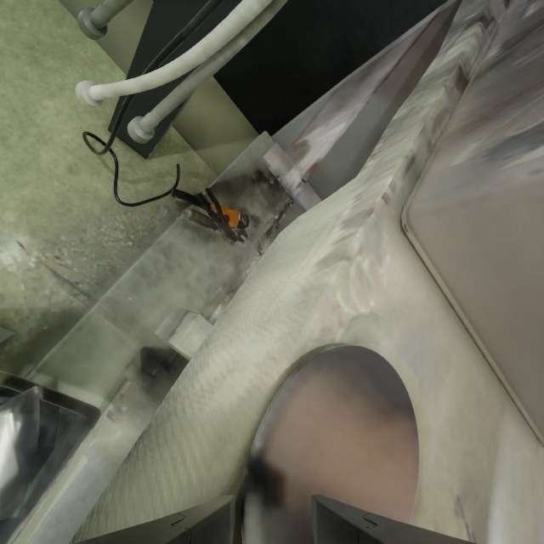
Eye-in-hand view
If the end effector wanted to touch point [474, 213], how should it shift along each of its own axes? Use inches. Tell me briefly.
4.4 inches to the right, 5.0 inches up and 1.6 inches forward in the hand's frame.
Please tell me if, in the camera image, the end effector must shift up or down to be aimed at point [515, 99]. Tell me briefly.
Up from the camera's view.
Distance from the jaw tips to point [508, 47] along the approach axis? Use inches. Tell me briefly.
Approximately 5.4 inches.
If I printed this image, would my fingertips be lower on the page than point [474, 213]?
Yes.
